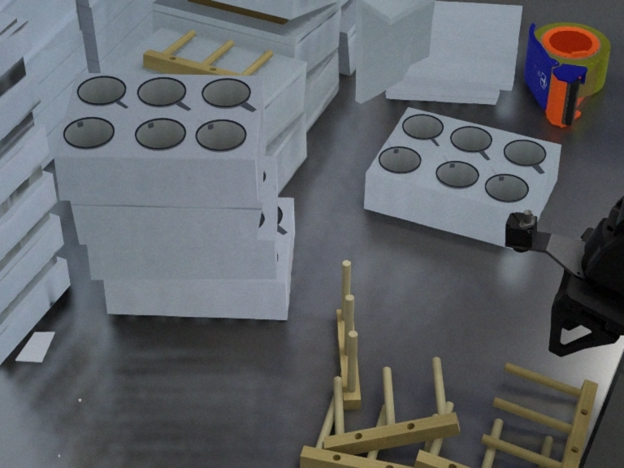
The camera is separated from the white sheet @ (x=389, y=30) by 1.6 meters.
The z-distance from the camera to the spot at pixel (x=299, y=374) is 1.5 meters.
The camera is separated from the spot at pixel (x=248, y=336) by 1.5 meters.
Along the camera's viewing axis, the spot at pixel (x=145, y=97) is 1.4 meters out.
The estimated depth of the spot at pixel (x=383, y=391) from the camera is 1.4 meters.
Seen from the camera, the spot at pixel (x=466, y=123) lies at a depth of 1.7 meters.
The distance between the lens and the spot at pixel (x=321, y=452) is 1.3 meters.
